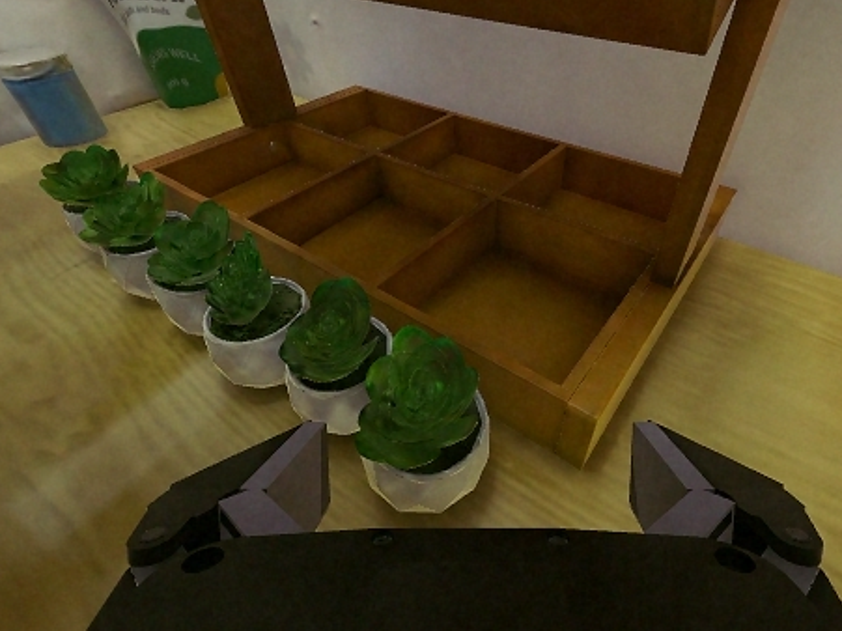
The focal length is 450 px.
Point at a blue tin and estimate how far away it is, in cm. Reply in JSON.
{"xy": [75, 118], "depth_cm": 51.2}
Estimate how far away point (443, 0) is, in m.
0.220
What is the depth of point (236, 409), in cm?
26.7
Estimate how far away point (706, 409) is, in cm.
26.8
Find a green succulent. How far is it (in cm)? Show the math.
Pixel: (421, 432)
Opposite edges: (421, 328), (421, 511)
Size in the image = 511 - 328 = 183 px
Physical size ≈ 8.1 cm
Distance from the camera = focal length × physical size / size in the image = 450 × 8.1 / 183 = 19.9 cm
